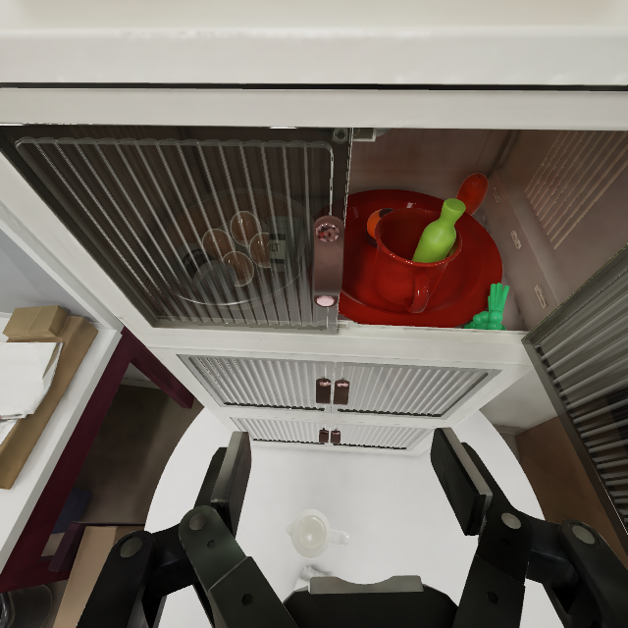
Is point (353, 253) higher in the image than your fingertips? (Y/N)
Y.
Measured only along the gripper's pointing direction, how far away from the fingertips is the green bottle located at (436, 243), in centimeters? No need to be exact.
19 cm.
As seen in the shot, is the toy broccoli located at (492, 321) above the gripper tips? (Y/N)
Y.
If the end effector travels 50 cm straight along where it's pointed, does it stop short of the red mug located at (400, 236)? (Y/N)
N.
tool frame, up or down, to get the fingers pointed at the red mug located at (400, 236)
Up.
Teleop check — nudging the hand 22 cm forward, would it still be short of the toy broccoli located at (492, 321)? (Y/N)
N.
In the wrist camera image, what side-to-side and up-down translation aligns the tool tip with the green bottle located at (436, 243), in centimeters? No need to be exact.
11 cm right and 6 cm up.
